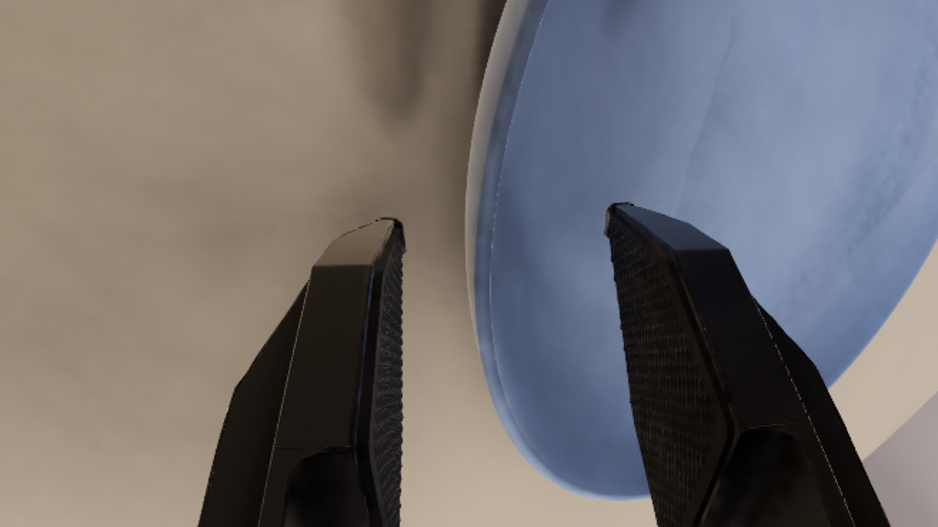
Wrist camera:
**How far should the end effector advance along its axis to be level with point x=329, y=172? Use a full sentence.**
Counting only the direction the gripper points, point x=329, y=172 is ahead of the jaw tips by 0.8 cm.

**The gripper needs to line up with point x=801, y=167; what side-to-side move does that take? Use a full sentence.**
In the left-right direction, point x=801, y=167 is displaced from the claw by 8.4 cm right.

**In the approach direction, what's the distance between the fingertips and point x=801, y=167? Use a full sentence.**
The remaining forward travel before the fingers are even with point x=801, y=167 is 6.5 cm.

**I need to center on point x=329, y=172. Shift left or right? Use a full sentence.**
The side of the gripper that point x=329, y=172 is on is the left.

